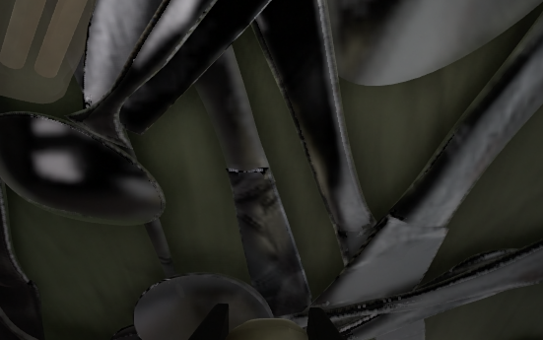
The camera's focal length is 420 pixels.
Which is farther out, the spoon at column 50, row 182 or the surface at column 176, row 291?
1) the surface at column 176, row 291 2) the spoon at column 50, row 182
1
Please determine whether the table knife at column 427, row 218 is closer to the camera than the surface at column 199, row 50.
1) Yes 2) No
2
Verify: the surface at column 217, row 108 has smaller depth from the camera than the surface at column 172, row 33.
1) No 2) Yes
1
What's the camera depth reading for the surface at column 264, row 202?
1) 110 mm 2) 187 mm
1
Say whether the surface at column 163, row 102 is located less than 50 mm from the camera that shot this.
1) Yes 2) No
2
